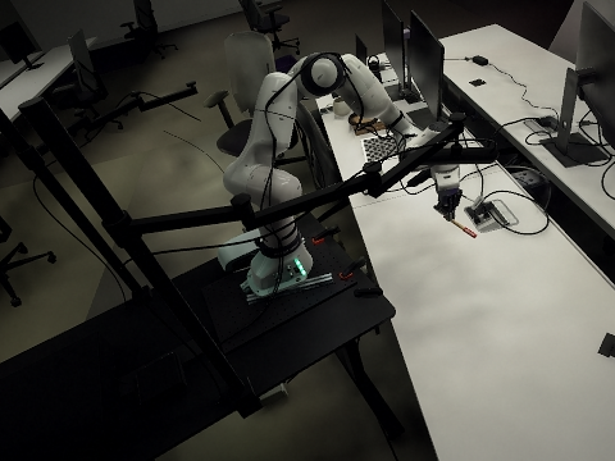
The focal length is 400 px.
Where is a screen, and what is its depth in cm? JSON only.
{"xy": [392, 33], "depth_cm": 222.6}
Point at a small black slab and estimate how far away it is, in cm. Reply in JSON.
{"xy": [609, 347], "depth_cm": 108.2}
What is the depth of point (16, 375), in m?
1.150
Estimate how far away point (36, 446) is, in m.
0.973
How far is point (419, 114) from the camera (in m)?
2.230
